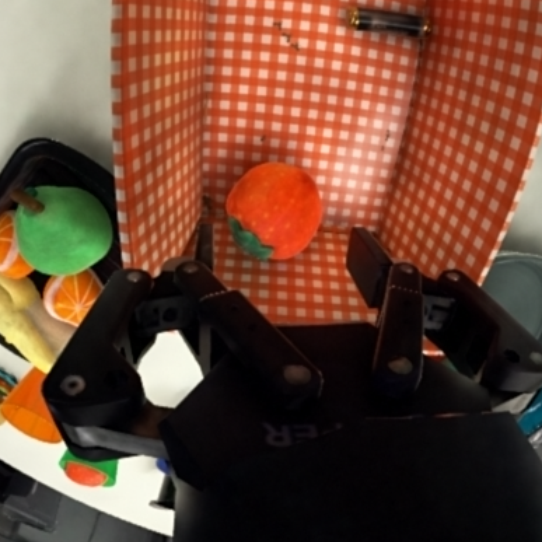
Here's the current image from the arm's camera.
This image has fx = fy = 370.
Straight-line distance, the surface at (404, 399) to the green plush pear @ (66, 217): 0.184 meters.
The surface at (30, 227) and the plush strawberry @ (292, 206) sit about 0.145 meters from each other.
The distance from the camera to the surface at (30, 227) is 0.171 meters.
